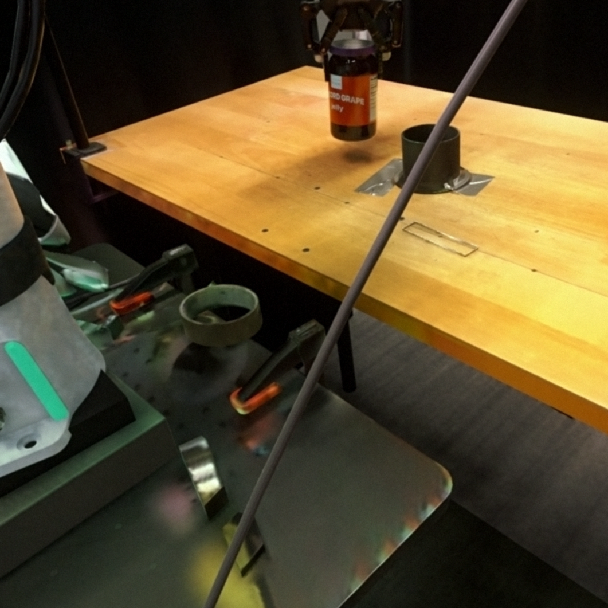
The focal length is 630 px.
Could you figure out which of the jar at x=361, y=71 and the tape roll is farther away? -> the jar
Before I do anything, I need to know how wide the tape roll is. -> 8.0 centimetres
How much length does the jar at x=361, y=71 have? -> 11.8 centimetres
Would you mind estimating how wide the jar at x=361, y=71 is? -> 7.0 centimetres
